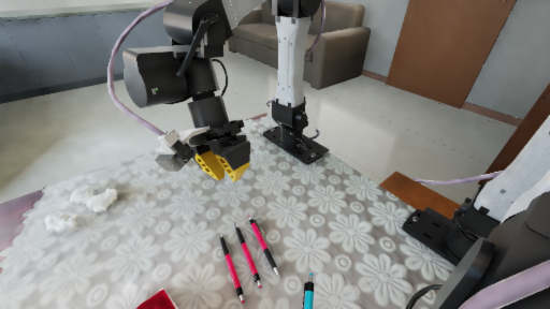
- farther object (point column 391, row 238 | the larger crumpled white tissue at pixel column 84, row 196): the larger crumpled white tissue at pixel column 84, row 196
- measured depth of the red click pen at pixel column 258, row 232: 478 mm
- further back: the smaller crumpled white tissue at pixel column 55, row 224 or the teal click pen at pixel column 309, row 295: the smaller crumpled white tissue
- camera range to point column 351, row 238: 477 mm
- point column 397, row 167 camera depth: 1821 mm
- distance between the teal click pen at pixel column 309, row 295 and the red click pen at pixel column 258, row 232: 193 mm
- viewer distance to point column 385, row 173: 1773 mm
